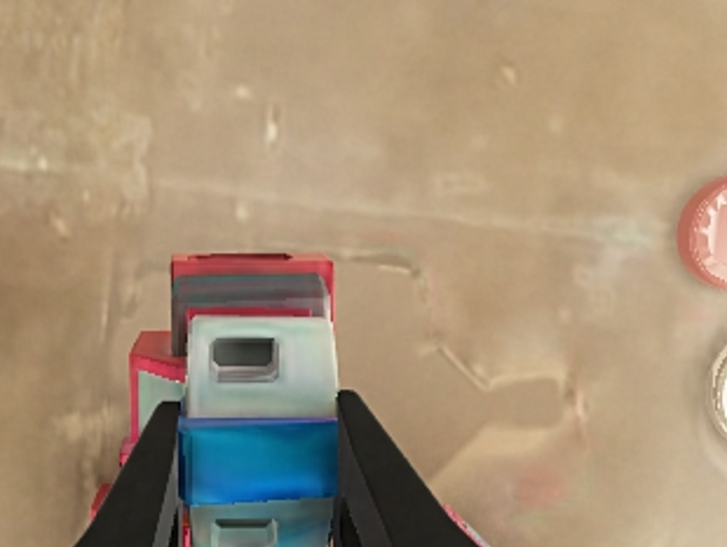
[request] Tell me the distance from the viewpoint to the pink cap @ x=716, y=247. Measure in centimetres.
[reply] 23.8 cm
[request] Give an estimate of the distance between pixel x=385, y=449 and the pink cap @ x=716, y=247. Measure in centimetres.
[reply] 17.1 cm
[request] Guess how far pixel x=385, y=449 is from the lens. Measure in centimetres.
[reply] 9.7 cm
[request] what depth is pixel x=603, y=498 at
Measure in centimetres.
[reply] 25.0 cm
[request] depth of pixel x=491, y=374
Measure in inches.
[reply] 9.4 in
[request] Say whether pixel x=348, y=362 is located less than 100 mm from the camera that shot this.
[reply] no
